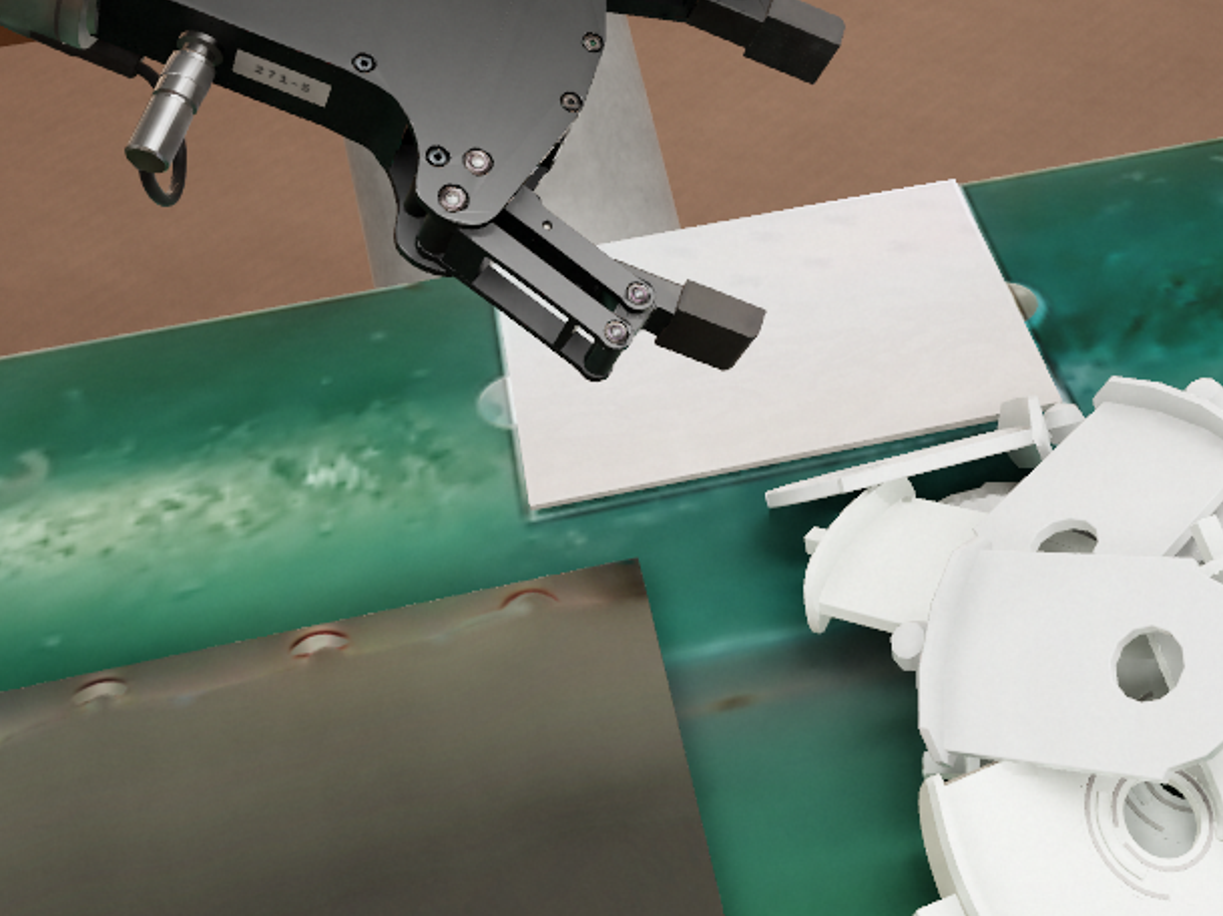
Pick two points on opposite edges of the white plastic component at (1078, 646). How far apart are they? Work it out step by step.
Real size ~ 5.5 cm
Endpoints: (1069, 770), (1085, 554)
Size in the image = sqrt((1085 - 1069)**2 + (770 - 554)**2) = 217 px
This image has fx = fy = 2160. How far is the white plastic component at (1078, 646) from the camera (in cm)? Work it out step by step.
Distance = focal length * real size / size in the image = 2160 * 5.5 / 217 = 54.7 cm
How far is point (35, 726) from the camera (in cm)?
60.6
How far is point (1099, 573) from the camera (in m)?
0.549
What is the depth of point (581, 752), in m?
0.587
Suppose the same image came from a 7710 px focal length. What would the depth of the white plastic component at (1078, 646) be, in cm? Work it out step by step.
Distance = focal length * real size / size in the image = 7710 * 5.5 / 217 = 195.4 cm
